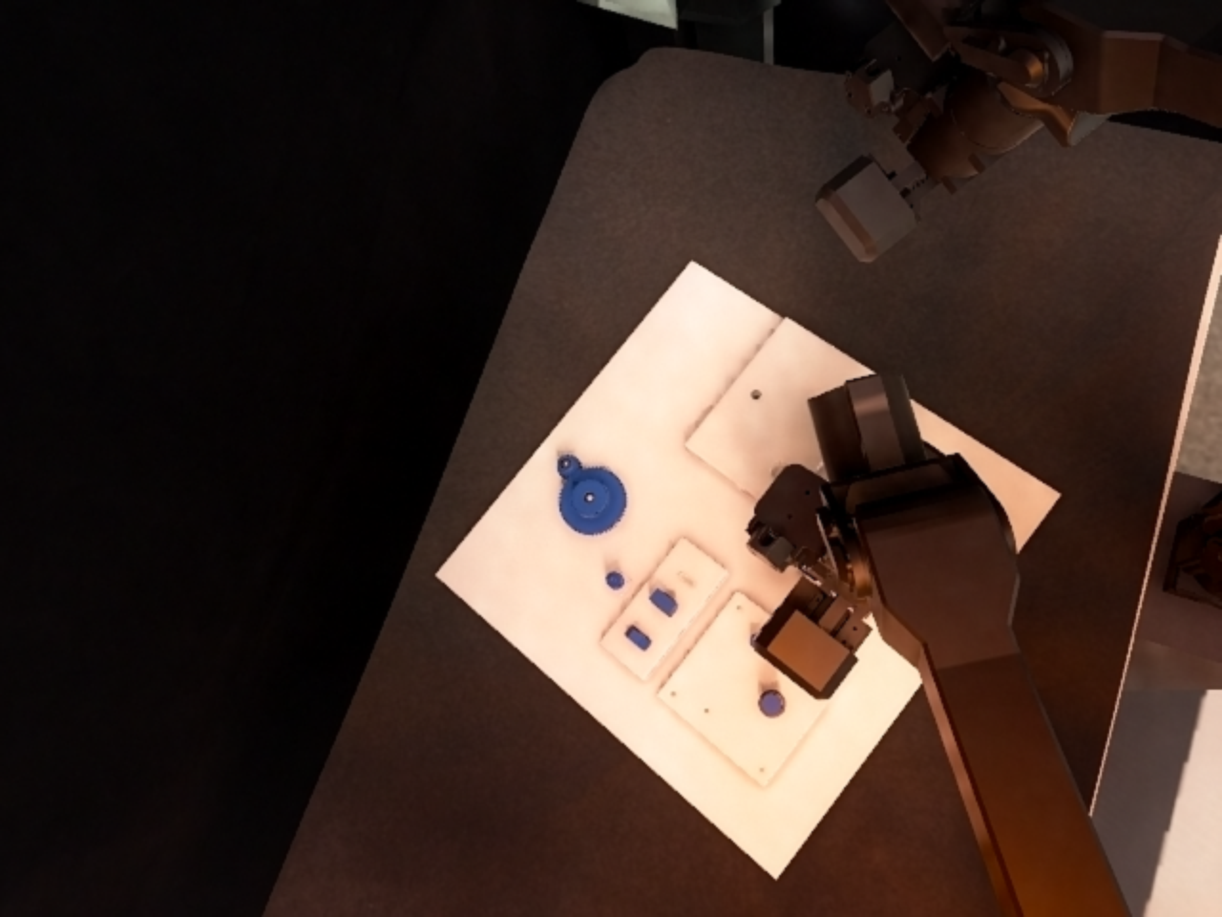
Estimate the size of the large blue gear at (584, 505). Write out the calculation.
Real span ≈ 6.3 cm
Endpoints: (561, 517), (624, 485)
Apparent span = √((624 - 561)² + (517 - 485)²) = 71 px
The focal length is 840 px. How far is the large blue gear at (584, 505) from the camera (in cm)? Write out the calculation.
Depth = focal length × real span / apparent span = 840 × 6.3 / 71 = 74.5 cm
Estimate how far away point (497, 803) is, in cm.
71.4
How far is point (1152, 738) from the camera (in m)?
1.12
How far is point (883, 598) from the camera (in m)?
0.38
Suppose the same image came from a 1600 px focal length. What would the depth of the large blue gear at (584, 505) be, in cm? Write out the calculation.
Depth = focal length × real span / apparent span = 1600 × 6.3 / 71 = 142.0 cm
